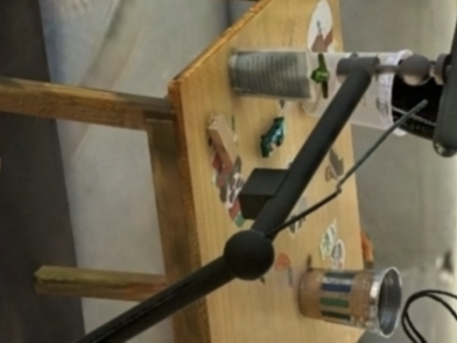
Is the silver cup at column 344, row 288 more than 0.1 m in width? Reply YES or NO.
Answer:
NO.
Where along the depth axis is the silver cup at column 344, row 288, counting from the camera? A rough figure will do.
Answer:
3.1 m.
